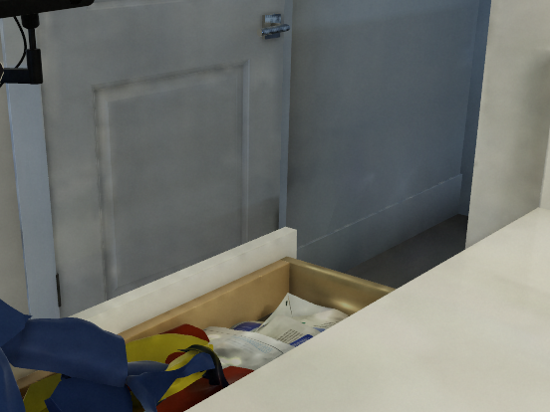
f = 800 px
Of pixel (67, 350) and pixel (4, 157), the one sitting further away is pixel (4, 157).
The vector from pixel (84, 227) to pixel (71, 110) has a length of 30 cm.
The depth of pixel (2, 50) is 170 cm.
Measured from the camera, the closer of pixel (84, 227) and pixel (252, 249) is pixel (252, 249).
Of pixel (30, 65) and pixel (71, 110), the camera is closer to pixel (30, 65).
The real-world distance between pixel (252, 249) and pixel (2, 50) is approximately 102 cm.
